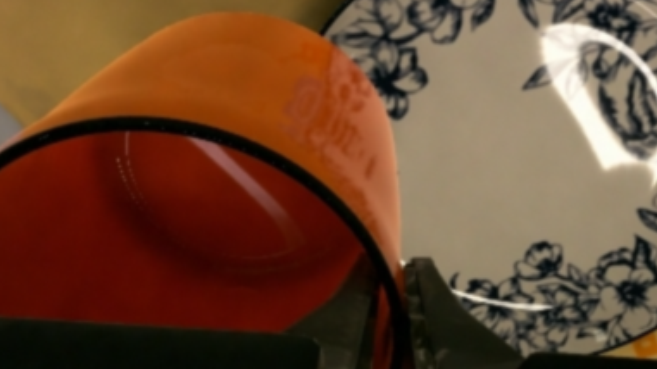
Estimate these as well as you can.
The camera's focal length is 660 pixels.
Determine whether point (93, 195) is located at a distance greater than 10 cm from the camera.

yes

Determine whether point (500, 90) is located at a distance greater than 50 cm from the camera.

no

Determine whether point (430, 293) is located at a distance greater than 5 cm from the camera.

yes

